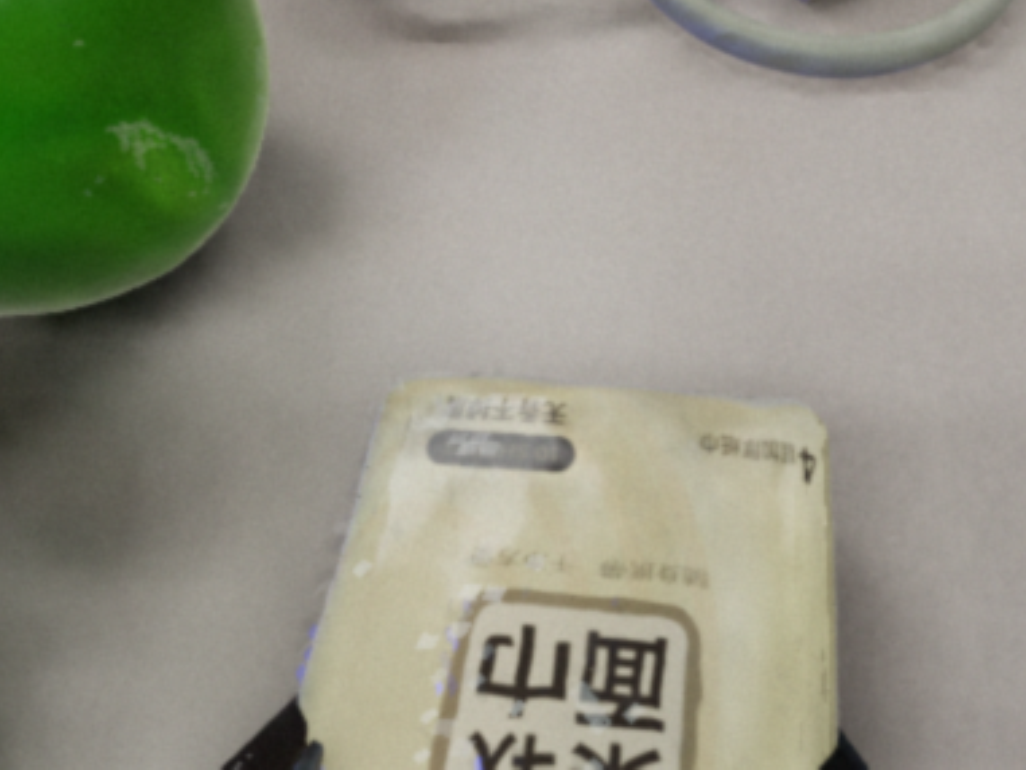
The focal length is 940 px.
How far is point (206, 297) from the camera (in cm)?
15.7
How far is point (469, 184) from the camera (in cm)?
16.9
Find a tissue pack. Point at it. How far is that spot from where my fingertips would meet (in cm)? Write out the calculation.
Where the fingertips would meet: at (571, 719), depth ≈ 10.4 cm
Tissue pack: at (696, 650), depth ≈ 8.9 cm
Ahead = object depth − fingertip depth = 8.9 − 10.4 = -1.5 cm
Right of the fingertips ≈ 1.3 cm
Down from the fingertips ≈ -1.3 cm
Straight-line distance = √(ahead² + right² + down²) = √((-1.5)² + 1.3² + (-1.3)²) = 2.4 cm
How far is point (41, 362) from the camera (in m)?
0.151
